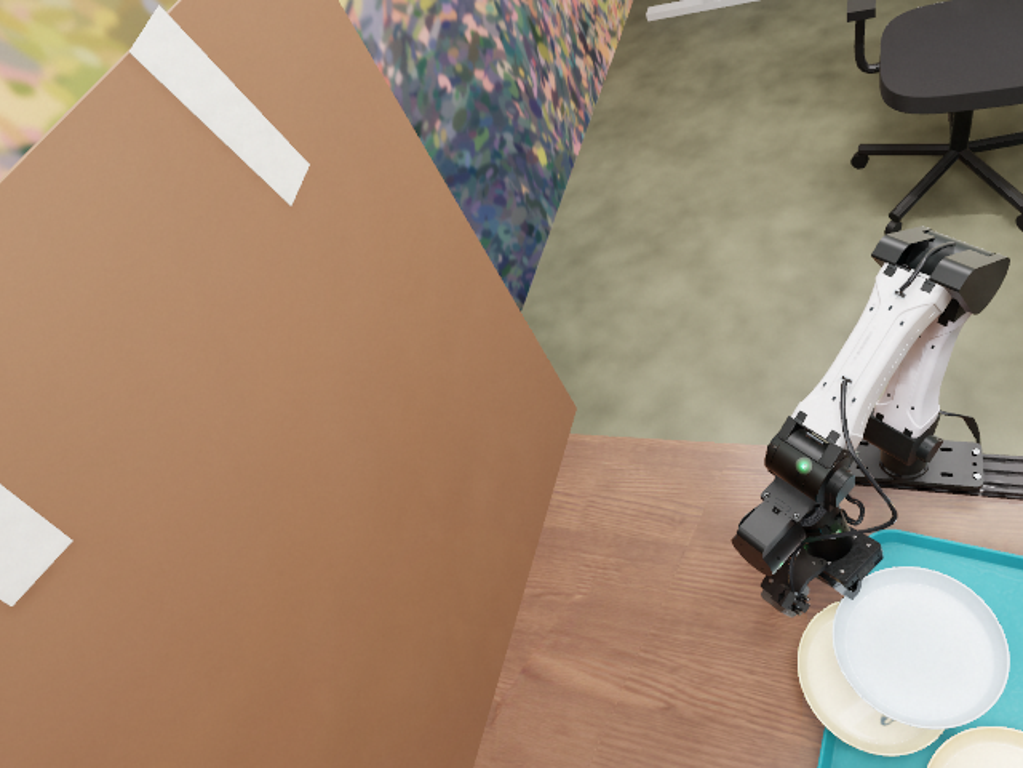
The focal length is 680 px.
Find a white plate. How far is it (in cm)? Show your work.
Position in the image: (902, 663)
Opposite edges: (867, 702), (975, 593)
Apparent size = sqrt((975 - 867)^2 + (702 - 593)^2) = 153 px
Physical size ≈ 18.2 cm
Distance from the camera = focal length * physical size / apparent size = 680 * 18.2 / 153 = 80.9 cm
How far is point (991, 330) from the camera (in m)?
1.913
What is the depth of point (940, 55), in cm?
190.7
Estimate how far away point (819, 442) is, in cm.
69.2
